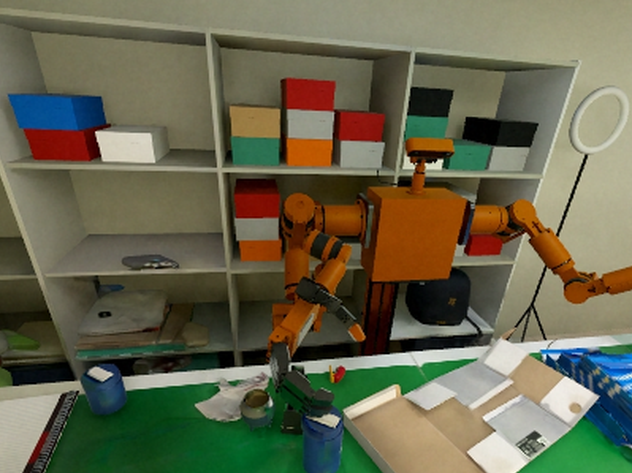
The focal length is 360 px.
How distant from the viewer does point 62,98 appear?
1457 millimetres

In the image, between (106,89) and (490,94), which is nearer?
(106,89)

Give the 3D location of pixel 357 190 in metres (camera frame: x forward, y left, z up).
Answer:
(2.189, -0.250, 0.247)

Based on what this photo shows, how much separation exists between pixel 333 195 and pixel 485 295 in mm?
1121

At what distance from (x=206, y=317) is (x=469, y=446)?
1671 millimetres

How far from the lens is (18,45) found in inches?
63.85

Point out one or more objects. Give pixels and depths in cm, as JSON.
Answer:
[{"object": "unfolded cardboard box", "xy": [450, 453], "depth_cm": 76.6}, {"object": "spiral notebook", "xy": [24, 448], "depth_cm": 75.9}, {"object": "round footed cup", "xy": [260, 412], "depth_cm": 79.3}]

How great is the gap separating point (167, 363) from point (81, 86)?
4.419 ft

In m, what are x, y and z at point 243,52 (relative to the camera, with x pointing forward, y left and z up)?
(1.880, 0.335, 0.839)

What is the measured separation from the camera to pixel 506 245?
2015mm

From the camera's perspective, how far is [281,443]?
0.79 metres

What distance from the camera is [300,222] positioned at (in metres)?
1.12

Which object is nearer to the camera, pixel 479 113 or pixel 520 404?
pixel 520 404

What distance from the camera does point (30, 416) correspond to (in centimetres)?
84.1

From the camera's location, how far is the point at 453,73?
205.6 cm

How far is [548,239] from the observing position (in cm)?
122.6

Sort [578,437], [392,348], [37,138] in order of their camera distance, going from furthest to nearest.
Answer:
[392,348], [37,138], [578,437]

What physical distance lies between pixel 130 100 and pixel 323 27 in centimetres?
98.1
